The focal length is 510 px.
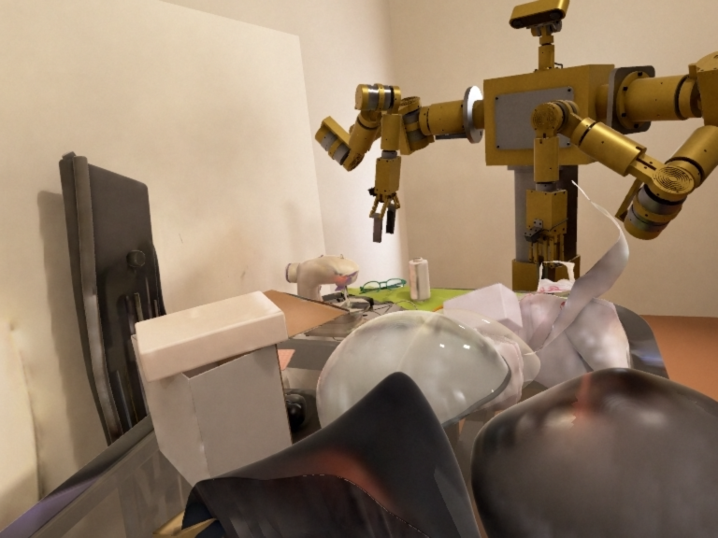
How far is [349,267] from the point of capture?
3.829ft

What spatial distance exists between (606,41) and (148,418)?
2689mm

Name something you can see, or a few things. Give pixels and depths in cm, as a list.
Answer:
- white plastic bag (588, 345): 80.4 cm
- white thread spool (422, 289): 136.3 cm
- green eyeglasses (375, 285): 148.9 cm

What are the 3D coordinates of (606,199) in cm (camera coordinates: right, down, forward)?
(134.3, -37.8, 275.9)

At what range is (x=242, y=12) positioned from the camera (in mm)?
1476

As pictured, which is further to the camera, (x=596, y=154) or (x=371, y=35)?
(x=371, y=35)

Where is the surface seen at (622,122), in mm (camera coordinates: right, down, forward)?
(661, -368, 1276)

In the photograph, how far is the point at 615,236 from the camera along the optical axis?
2.800 m

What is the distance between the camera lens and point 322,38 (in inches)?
78.48

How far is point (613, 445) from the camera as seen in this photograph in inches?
16.08

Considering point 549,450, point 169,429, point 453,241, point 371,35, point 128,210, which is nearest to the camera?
point 549,450

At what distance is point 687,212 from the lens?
2.649m

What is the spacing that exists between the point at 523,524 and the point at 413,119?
143.5cm

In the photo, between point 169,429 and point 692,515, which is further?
point 169,429

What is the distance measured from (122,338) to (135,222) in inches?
8.88

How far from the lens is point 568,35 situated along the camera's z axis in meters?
2.590

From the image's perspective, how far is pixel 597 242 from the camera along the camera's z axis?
9.314 ft

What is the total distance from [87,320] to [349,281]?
1.764 ft
